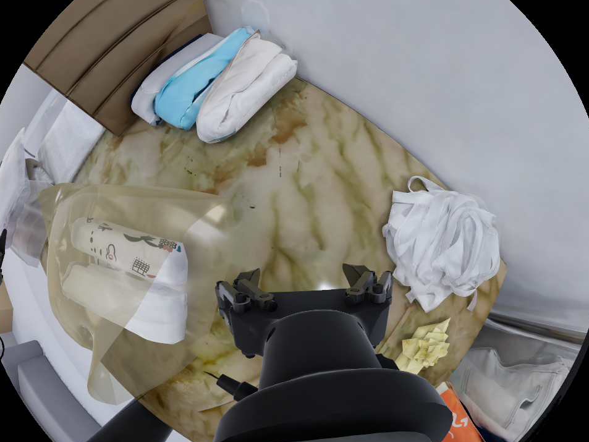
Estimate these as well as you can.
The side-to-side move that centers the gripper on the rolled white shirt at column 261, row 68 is 59 mm left.
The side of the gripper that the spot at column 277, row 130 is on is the left.
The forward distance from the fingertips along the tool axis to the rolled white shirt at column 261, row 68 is 103 mm.
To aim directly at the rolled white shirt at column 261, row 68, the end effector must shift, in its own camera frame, up.
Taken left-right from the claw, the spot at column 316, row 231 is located 27 mm right.
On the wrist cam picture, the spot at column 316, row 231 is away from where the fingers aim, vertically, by 25 mm up.
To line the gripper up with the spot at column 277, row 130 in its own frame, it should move 33 mm left and 192 mm up.
